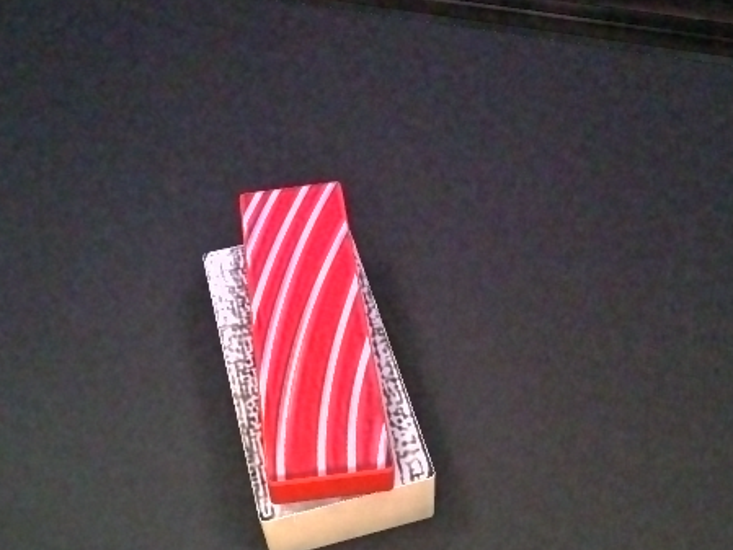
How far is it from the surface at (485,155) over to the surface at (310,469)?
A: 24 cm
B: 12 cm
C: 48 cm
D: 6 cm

B

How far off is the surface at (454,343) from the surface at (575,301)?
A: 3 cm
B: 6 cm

A

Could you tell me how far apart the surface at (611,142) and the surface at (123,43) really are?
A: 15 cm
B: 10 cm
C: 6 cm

A

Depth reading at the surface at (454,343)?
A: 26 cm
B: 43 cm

A

